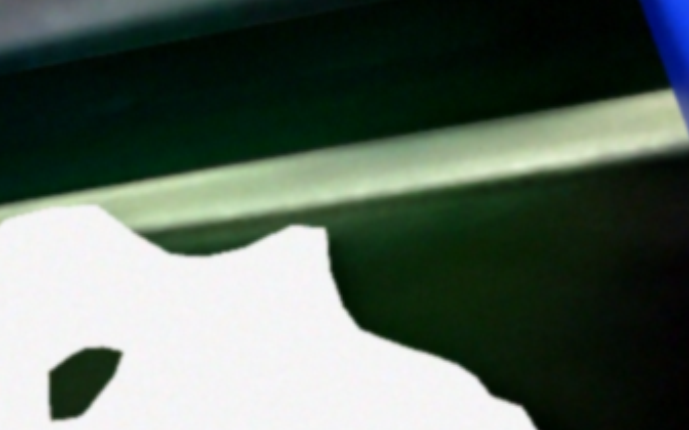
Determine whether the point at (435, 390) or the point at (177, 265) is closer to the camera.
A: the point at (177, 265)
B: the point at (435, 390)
B
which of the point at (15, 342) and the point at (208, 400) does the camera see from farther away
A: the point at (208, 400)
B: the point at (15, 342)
B
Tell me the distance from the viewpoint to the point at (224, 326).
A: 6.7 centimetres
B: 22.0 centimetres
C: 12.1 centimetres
B
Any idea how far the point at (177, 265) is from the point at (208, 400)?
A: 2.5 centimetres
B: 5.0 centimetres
B
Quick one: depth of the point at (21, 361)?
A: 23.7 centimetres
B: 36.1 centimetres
A
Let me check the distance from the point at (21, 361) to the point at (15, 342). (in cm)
0.7 centimetres.
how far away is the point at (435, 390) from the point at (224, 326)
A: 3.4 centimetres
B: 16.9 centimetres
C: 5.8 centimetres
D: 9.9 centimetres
C
